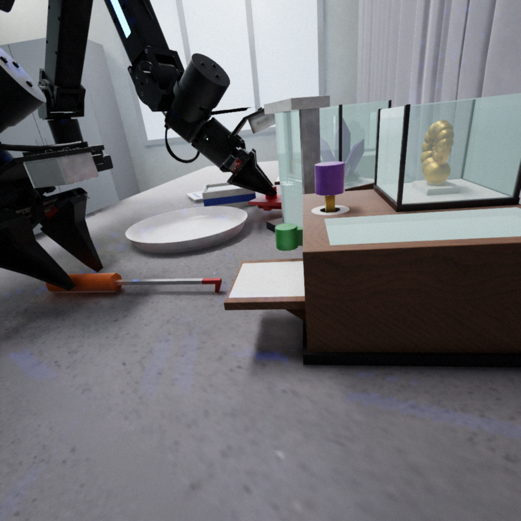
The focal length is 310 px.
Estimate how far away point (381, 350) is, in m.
0.195
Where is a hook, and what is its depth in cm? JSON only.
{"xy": [114, 285], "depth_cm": 32.4}
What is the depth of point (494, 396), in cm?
16.9
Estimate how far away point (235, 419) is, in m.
0.172
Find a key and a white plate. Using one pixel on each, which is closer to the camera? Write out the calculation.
Key: at (325, 173), depth ≈ 22.7 cm
White plate: at (198, 230), depth ≈ 49.7 cm
Depths: 22.7 < 49.7
Answer: key
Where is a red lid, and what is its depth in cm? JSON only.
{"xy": [262, 200], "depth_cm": 52.9}
